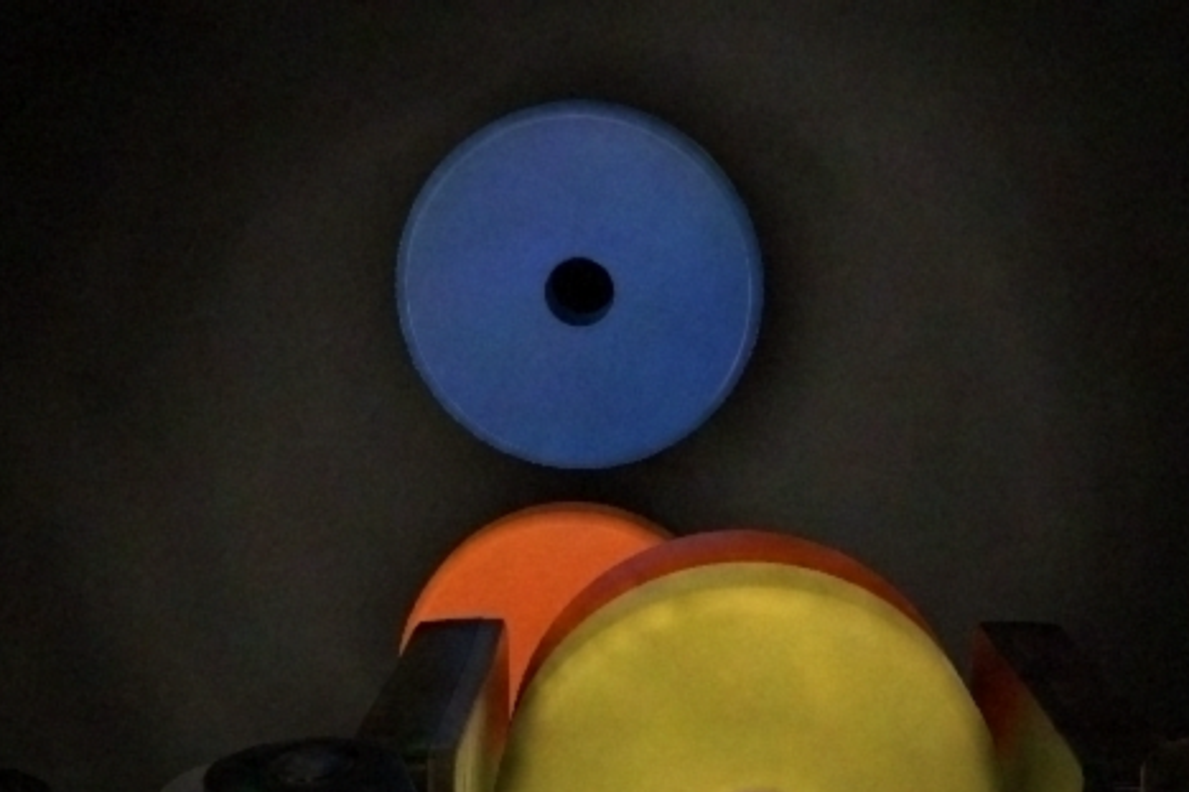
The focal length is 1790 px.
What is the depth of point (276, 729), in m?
0.202
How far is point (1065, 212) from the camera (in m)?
0.185
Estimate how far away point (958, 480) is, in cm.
19.8
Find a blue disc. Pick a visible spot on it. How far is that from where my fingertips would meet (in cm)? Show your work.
Where the fingertips would meet: at (737, 737), depth ≈ 14.7 cm
Blue disc: at (696, 289), depth ≈ 18.2 cm
Forward = object depth − fingertip depth = 18.2 − 14.7 = 3.5 cm
Right of the fingertips ≈ -0.2 cm
Down from the fingertips ≈ -4.0 cm
Total distance = √(forward² + right² + down²) = √(3.5² + (-0.2)² + (-4.0)²) = 5.3 cm
